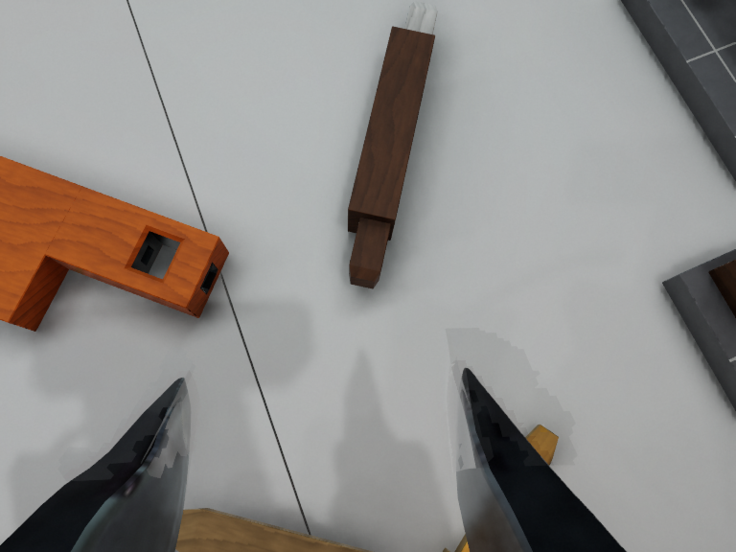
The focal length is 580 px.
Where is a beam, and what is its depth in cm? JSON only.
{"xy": [32, 270], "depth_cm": 17.3}
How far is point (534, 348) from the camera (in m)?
0.190
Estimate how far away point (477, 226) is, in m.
0.200
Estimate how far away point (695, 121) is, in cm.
21.4
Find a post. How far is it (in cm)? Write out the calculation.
Pixel: (397, 103)
Opposite edges: (365, 138), (410, 148)
Span in the image = √((410 - 365)² + (148 - 138)²) = 46 px
Actual span ≈ 1.5 cm
Distance = focal length × actual span / span in the image = 580 × 1.5 / 46 = 18.9 cm
